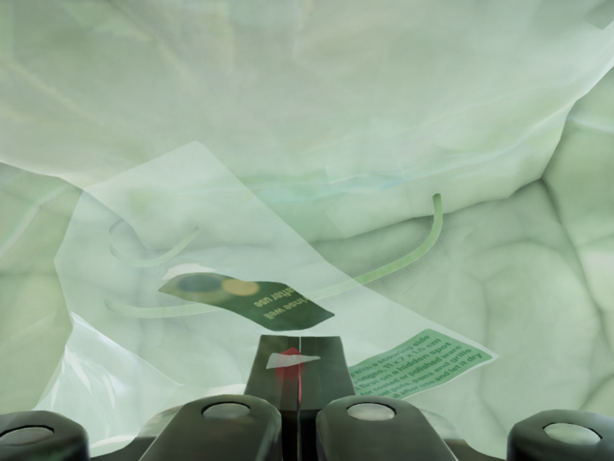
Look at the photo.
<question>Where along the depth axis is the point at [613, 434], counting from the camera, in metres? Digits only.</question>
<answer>0.062</answer>
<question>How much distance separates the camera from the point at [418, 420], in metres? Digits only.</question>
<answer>0.065</answer>
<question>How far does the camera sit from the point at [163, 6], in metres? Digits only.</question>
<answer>0.074</answer>
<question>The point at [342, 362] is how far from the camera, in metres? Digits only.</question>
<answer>0.095</answer>
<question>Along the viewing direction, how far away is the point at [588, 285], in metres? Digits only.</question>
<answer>0.201</answer>
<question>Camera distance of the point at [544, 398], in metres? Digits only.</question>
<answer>0.199</answer>
